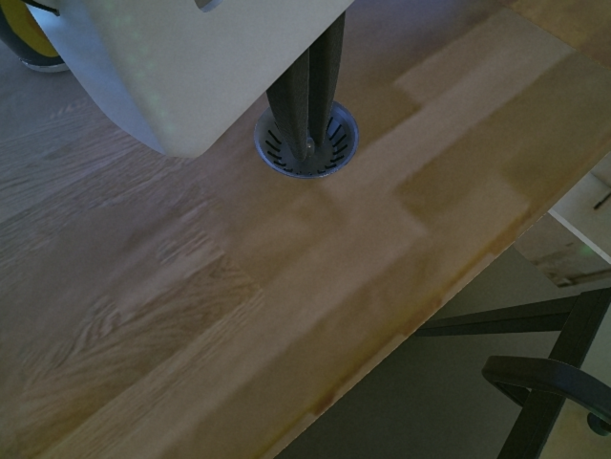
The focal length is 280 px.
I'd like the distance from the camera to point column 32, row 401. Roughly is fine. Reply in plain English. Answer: 8 inches from the camera.
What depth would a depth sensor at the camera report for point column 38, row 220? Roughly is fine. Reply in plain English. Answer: Close to 11 inches.
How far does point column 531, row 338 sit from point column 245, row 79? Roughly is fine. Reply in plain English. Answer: Just about 53 inches.
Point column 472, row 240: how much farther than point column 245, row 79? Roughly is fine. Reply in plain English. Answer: Something like 6 inches.
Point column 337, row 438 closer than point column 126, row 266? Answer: No
